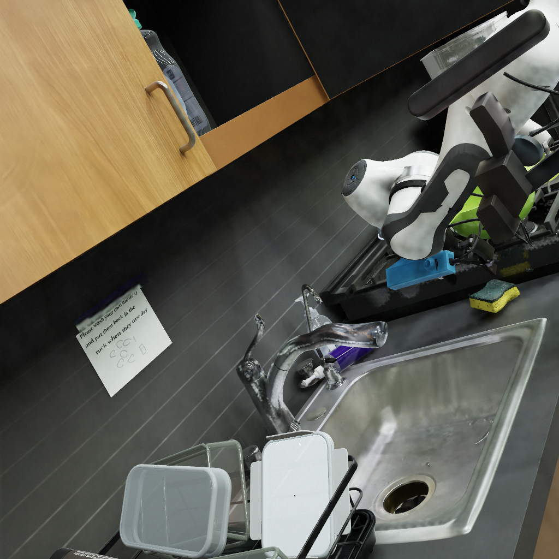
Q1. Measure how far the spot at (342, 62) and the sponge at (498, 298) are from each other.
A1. 1.8 feet

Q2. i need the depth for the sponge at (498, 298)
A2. 4.6 feet

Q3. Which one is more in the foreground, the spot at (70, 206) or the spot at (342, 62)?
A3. the spot at (70, 206)

